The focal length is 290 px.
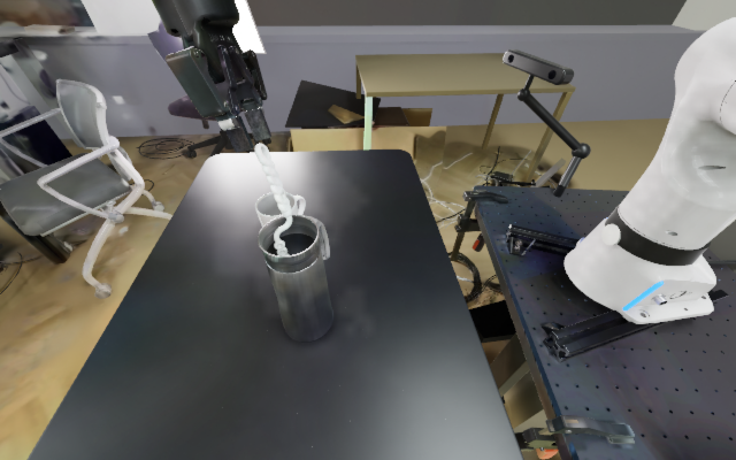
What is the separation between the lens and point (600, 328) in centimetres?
47.8

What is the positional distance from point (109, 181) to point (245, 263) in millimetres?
1153

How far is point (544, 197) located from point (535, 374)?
18.71 inches

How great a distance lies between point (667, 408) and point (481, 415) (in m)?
0.26

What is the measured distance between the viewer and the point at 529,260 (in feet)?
2.01

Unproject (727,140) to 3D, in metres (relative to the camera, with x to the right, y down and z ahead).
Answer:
(0.441, -0.109, 0.361)

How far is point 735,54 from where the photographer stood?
12.57 inches

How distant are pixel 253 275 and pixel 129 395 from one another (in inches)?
10.63

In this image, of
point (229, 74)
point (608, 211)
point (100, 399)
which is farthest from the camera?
point (608, 211)

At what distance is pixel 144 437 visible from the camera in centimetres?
42.7

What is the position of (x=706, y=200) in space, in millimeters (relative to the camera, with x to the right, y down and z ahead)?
(413, -36, 359)

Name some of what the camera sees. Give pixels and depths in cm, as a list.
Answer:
- white brush [263, 160]: 37.4 cm
- tall grey metallic container [309, 289]: 43.3 cm

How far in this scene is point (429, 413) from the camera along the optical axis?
17.87 inches

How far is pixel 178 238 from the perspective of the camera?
71.4 centimetres

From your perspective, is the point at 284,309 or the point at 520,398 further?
the point at 520,398

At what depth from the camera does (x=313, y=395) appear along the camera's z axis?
1.542 feet

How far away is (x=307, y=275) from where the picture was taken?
0.41 metres

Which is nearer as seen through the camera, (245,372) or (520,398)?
(245,372)
